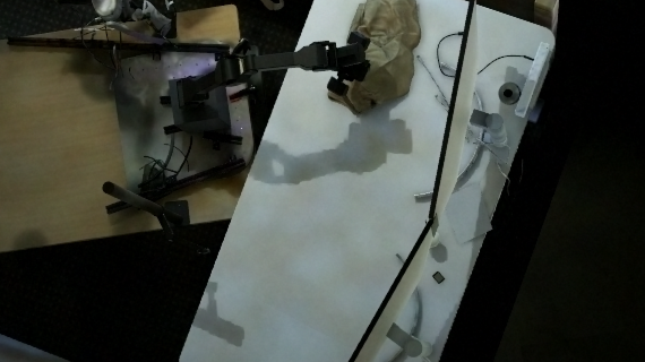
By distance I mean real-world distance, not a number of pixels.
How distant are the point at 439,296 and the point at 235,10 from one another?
1.16 m

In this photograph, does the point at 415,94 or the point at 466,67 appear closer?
the point at 466,67

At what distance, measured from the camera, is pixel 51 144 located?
4853 millimetres

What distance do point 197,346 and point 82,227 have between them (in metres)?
0.61

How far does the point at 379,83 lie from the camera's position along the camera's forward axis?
4450 millimetres

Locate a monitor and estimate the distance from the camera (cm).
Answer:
(414, 347), 399.4 cm

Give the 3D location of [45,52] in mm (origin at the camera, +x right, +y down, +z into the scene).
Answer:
(-901, -418, 4891)

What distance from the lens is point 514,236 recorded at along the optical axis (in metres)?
5.28

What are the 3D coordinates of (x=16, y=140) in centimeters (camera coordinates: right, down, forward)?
(-99.2, -13.0, 486.7)

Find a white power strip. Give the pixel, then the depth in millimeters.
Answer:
(542, 52), 4394 millimeters

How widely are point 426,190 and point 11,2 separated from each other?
6.808 ft

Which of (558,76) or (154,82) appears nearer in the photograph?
(154,82)

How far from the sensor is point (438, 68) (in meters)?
4.50

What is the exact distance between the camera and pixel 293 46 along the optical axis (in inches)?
218.98

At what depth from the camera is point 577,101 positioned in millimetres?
5403

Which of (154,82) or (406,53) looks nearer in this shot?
(406,53)

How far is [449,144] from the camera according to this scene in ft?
12.93

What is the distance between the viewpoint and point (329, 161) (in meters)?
4.51

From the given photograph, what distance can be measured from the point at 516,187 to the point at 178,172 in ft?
4.38
